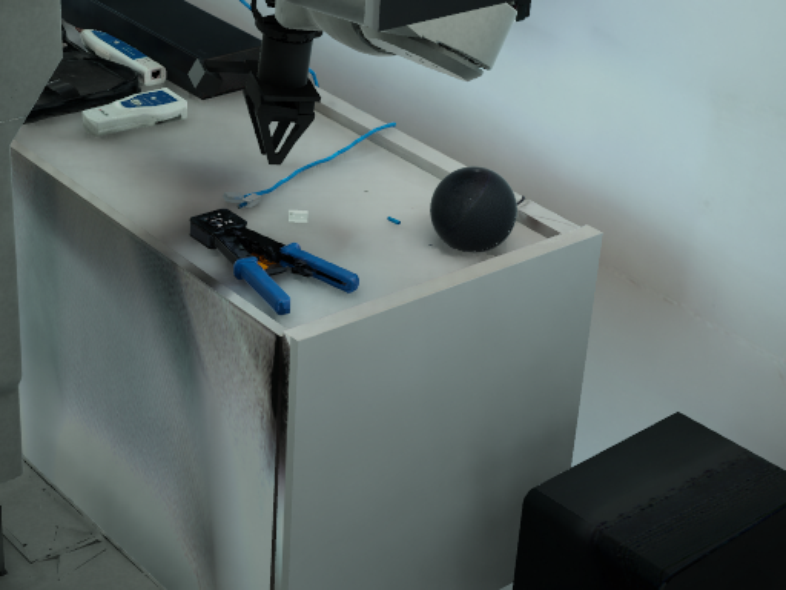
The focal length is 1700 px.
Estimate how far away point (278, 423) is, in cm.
175.5
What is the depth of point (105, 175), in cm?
204.3
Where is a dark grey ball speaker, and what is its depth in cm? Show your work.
Location: (479, 203)
Edges: (429, 209), (517, 209)
Size in pixels = 517 - 429 = 88 px
Actual size: about 9.8 cm
Depth = focal length * actual size / size in pixels = 1700 * 9.8 / 88 = 189.3 cm
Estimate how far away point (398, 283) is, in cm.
185.0
